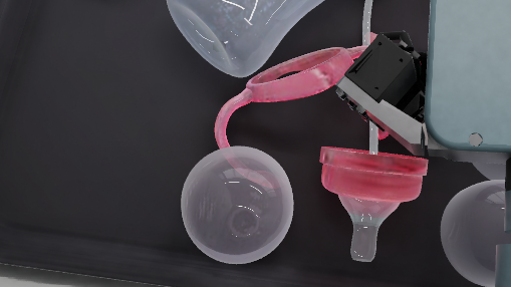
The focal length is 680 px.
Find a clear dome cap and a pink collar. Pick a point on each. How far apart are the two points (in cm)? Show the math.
Clear dome cap: pixel (236, 228), depth ~ 32.5 cm
Pink collar: pixel (353, 171), depth ~ 35.0 cm
Gap across the image ~ 6.2 cm
Depth gap = 35.0 - 32.5 = 2.5 cm
Distance = sqrt(gap across the image**2 + depth gap**2) = sqrt(6.2**2 + 2.5**2) = 6.7 cm
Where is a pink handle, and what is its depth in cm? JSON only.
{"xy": [327, 66], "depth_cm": 36.3}
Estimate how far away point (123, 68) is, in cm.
40.1
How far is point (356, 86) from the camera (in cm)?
27.0
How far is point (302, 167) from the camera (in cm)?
39.9
